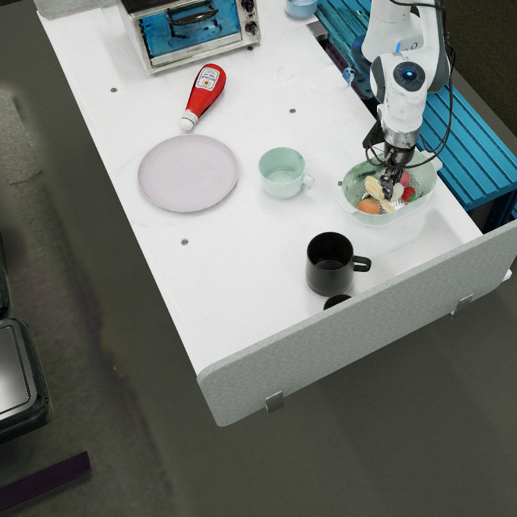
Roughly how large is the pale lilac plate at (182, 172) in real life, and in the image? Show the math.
Physical size ≈ 27.4 cm
Edges: (137, 183), (237, 163)
Apparent size = √((237 - 137)² + (183 - 163)²) = 102 px
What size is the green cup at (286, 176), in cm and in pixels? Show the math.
Physical size ≈ 13.7 cm
Edges: (276, 147), (293, 195)
Apparent size = √((293 - 276)² + (195 - 147)²) = 51 px
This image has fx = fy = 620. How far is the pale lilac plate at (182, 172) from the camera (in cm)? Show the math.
Depth = focal length × physical size / apparent size = 620 × 27.4 / 102 = 166.5 cm
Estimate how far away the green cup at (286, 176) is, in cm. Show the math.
Depth = focal length × physical size / apparent size = 620 × 13.7 / 51 = 166.5 cm
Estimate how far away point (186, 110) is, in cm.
177.7
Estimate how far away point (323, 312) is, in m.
1.155
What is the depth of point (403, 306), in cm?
131.2
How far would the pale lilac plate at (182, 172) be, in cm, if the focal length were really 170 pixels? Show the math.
Depth = focal length × physical size / apparent size = 170 × 27.4 / 102 = 45.7 cm
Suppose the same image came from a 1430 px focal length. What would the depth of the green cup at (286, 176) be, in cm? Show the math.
Depth = focal length × physical size / apparent size = 1430 × 13.7 / 51 = 384.1 cm
